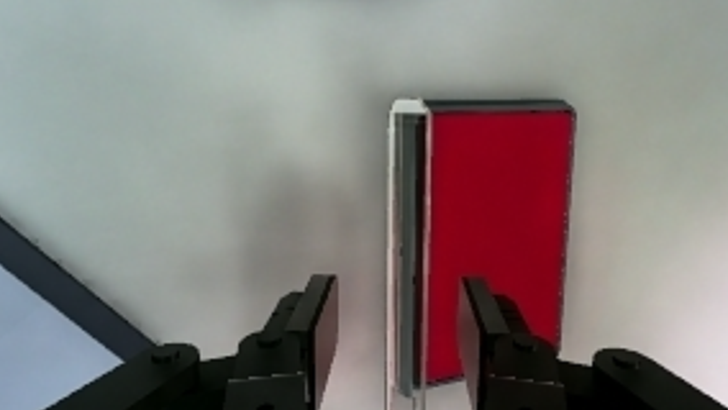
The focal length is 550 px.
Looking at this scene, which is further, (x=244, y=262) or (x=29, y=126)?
(x=244, y=262)

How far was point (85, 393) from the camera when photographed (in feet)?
0.32

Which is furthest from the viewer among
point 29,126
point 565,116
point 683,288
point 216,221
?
point 683,288

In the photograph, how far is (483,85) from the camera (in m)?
0.22

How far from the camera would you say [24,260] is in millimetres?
181

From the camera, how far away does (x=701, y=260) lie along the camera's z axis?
27.9 cm

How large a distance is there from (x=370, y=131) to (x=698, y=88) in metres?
0.17

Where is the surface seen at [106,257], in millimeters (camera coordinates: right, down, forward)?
(-86, 17, 192)

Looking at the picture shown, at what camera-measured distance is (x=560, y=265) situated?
0.788 ft

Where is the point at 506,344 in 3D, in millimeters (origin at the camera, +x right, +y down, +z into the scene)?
(29, 28, 111)

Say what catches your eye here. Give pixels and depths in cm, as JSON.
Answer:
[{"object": "clipboard", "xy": [52, 275], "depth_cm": 18.5}]

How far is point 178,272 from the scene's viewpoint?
0.20 m

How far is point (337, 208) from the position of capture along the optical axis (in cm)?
21.2

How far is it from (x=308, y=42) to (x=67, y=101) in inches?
3.11

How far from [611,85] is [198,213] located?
0.605 ft

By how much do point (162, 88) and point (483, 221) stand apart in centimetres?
13.0

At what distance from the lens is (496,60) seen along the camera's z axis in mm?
218

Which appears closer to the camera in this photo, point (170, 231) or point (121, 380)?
point (121, 380)
